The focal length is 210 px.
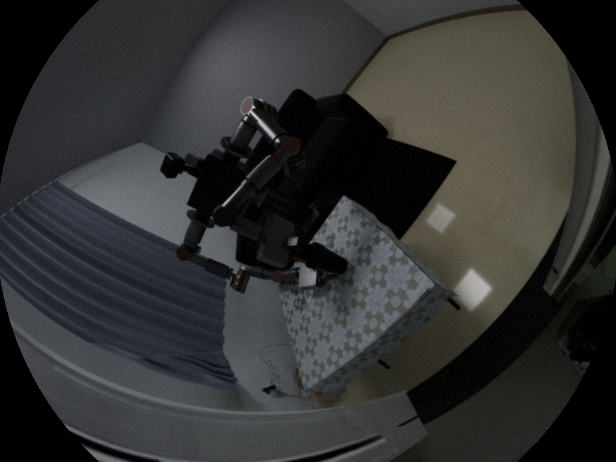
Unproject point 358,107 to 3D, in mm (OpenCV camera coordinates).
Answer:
(408, -987, 1496)

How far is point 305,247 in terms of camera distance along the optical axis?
2.356 feet

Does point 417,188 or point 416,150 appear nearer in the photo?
point 417,188

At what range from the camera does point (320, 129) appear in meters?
1.95

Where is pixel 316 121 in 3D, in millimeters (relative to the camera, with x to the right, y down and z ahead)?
(91, -1136, 2037)

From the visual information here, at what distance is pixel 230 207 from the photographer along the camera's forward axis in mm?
593

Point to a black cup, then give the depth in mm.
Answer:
[340, 263], 729 mm

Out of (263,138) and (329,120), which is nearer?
(329,120)

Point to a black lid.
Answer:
[316, 258]

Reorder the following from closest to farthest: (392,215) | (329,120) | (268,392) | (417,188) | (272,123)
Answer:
(272,123) < (268,392) < (417,188) < (392,215) < (329,120)

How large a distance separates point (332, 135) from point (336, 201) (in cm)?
67.7

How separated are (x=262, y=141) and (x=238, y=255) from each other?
3.825ft

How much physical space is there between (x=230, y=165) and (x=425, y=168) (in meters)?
1.22

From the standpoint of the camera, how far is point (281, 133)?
69.8cm

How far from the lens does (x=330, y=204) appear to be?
137.7 centimetres

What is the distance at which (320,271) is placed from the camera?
2.640 ft

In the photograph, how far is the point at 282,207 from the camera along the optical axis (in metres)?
1.42

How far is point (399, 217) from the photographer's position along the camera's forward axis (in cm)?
132.4

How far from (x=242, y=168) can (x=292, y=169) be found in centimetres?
38.4
